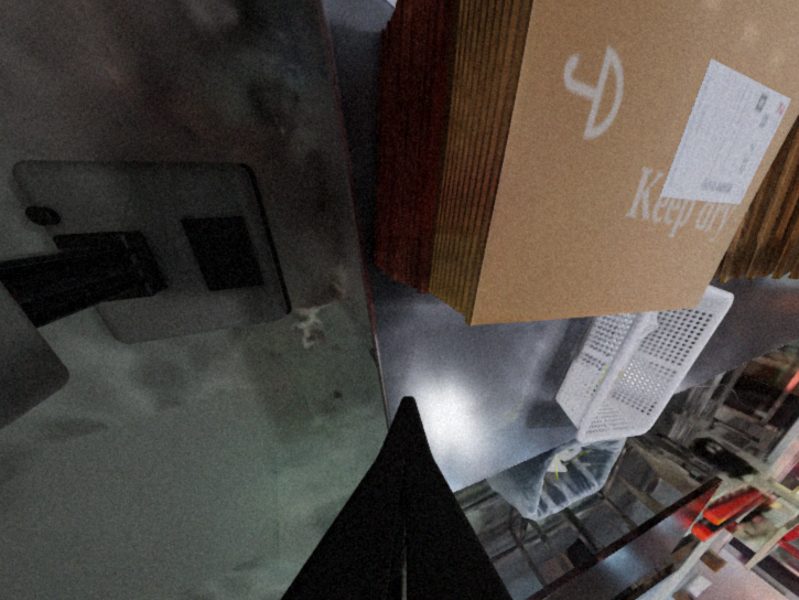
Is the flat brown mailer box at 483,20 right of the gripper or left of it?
right
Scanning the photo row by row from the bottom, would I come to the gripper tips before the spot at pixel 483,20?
yes
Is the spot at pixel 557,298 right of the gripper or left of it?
right
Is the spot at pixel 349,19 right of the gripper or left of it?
left
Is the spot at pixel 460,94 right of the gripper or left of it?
right
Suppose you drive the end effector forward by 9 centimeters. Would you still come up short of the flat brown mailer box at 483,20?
yes
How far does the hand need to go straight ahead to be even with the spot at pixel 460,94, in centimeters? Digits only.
16.8
